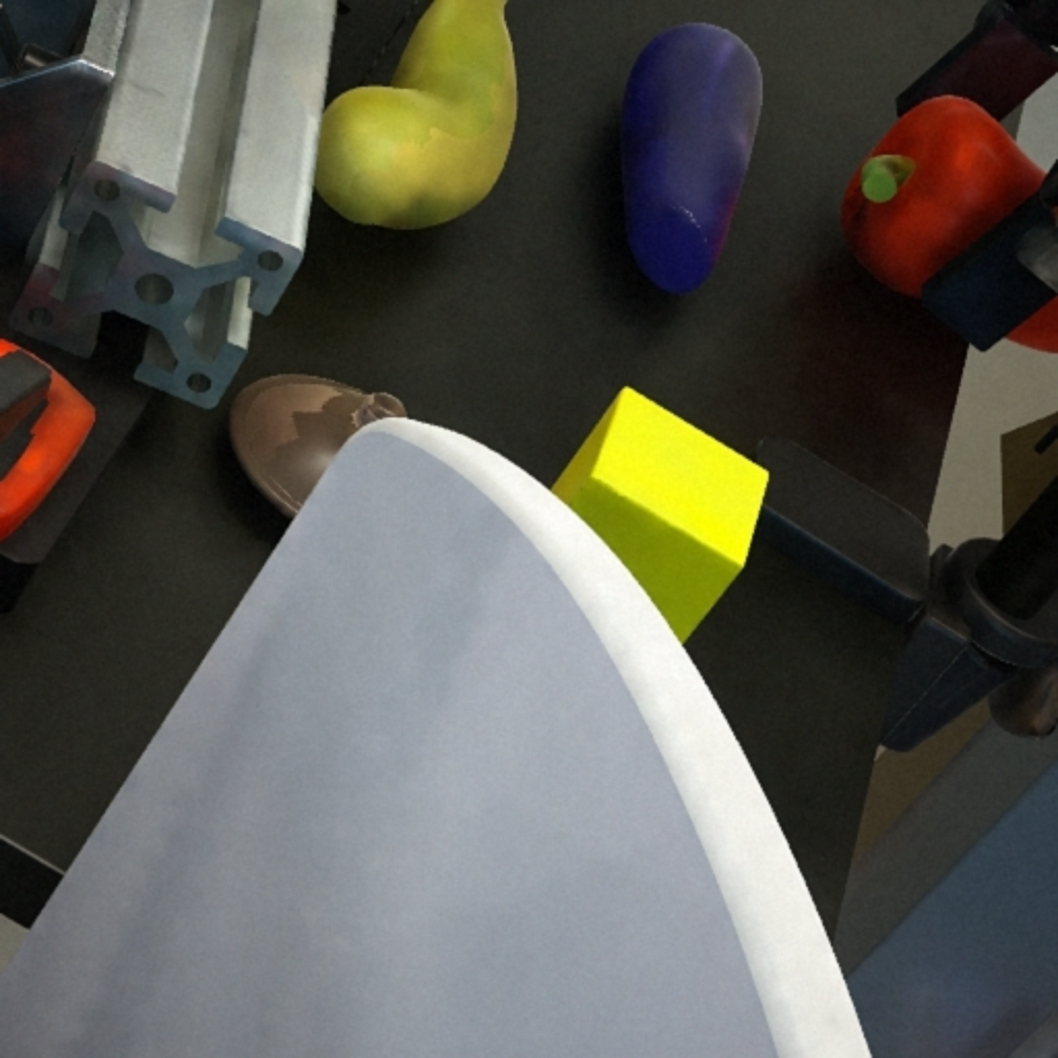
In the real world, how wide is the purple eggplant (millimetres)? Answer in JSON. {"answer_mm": 30}
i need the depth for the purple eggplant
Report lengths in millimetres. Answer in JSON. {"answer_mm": 651}
